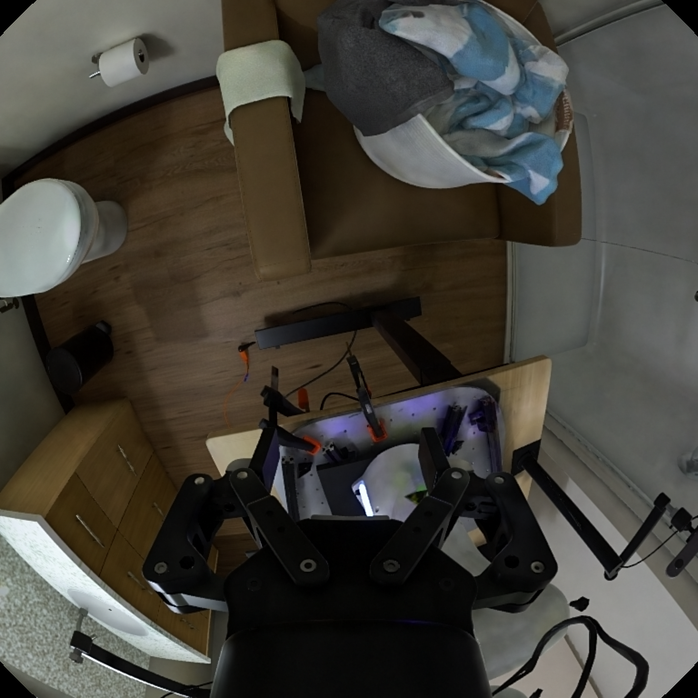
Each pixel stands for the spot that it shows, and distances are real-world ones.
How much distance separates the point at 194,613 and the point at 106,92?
235.0 centimetres

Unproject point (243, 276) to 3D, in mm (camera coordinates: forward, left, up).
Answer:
(1199, 415, 283)

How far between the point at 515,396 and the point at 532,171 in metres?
0.423

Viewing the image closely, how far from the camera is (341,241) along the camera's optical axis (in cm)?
78.1

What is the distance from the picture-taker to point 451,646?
0.154ft

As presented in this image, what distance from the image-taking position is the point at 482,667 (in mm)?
46

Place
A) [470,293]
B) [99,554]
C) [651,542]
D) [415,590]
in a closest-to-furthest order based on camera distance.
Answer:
[415,590] → [651,542] → [99,554] → [470,293]

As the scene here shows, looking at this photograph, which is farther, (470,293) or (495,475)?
(470,293)

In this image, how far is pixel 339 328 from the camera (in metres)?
1.238

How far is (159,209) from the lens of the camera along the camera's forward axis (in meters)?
1.035

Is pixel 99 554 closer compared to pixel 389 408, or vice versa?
pixel 389 408

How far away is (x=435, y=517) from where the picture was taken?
0.101 m

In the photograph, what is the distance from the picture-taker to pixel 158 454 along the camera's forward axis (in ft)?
4.709

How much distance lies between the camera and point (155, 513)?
125.2 centimetres

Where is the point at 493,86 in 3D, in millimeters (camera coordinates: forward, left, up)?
(390, -252, 455)

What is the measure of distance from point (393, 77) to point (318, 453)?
2.016 feet

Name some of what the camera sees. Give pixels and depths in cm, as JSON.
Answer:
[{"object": "gray towel", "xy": [377, 72], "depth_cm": 34.3}, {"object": "black pedal bin", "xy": [89, 350], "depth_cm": 101.3}, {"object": "pale green towel", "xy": [256, 72], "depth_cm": 39.7}, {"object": "white fabric basket", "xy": [415, 156], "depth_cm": 50.3}]

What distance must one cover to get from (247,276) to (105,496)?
107.3 centimetres
